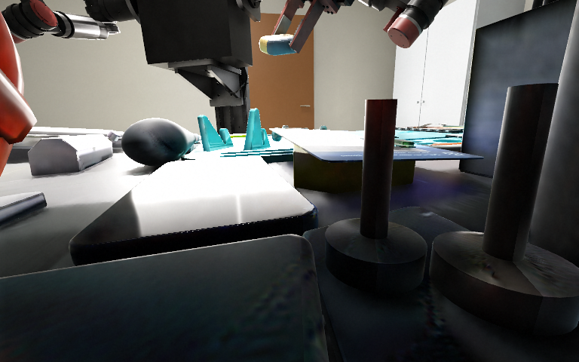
Q: Of the black air blower located at <143, 142> and the teal stand located at <208, 130>, which sits deeper in the scene?
A: That would be the teal stand.
Q: Guess how far the teal stands located at <253, 129> is from the lens.
A: It's about 257 mm away.
Q: Guess how far point <286, 213> is from the lens.
A: 81 mm.
Q: How far away from the viewer does point <342, 176> sit?
A: It's 124 mm away.
Q: Out of point <44, 251> and point <41, 25>, which one is the farther away?
A: Point <41, 25> is farther.
Q: what is distance between the black air blower located at <143, 142> and the teal stands located at <253, 129>
A: Around 105 mm, point to point.
Q: how far apart the teal stand located at <208, 130> and point <342, 176>
A: It comes to 204 mm.
